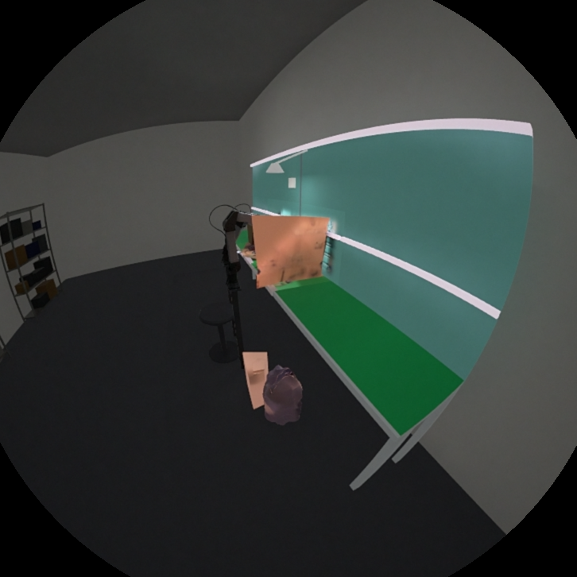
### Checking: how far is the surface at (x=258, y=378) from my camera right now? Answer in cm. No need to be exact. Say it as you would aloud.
One hundred twenty-nine centimetres

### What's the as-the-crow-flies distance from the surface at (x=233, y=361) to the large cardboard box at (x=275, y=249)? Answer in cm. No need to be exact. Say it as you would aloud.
One hundred seven centimetres

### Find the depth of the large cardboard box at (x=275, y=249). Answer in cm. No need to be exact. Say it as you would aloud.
One hundred twenty-six centimetres

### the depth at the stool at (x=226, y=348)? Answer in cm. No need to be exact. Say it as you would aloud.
One hundred eighty-seven centimetres

